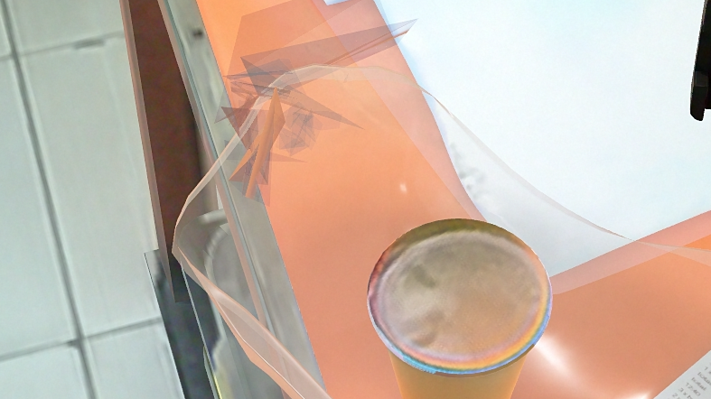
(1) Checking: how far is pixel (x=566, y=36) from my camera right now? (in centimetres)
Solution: 122.0 centimetres
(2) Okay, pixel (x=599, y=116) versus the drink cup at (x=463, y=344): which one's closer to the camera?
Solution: The drink cup at (x=463, y=344)
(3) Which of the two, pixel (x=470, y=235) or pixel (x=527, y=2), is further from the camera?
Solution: Pixel (x=527, y=2)
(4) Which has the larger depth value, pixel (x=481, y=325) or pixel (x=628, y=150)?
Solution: Pixel (x=628, y=150)
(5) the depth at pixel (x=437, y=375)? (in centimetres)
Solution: 101.5 centimetres
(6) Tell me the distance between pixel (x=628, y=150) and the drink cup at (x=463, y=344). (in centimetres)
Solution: 22.3 centimetres
